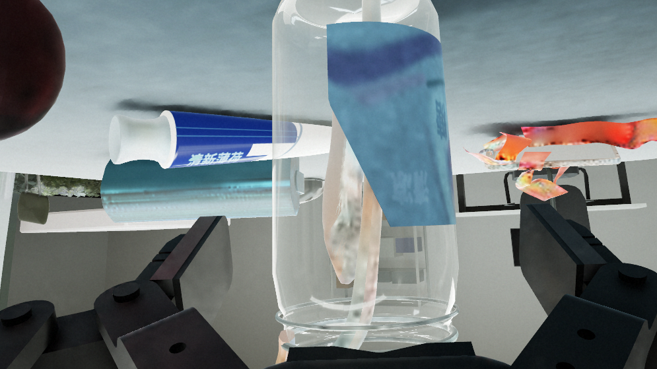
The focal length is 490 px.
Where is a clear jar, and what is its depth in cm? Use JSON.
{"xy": [342, 158], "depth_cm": 13.1}
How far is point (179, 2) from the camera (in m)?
0.165
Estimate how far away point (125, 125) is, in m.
0.274
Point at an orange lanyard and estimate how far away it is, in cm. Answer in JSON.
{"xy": [540, 154], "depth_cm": 38.5}
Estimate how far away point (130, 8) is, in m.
0.168
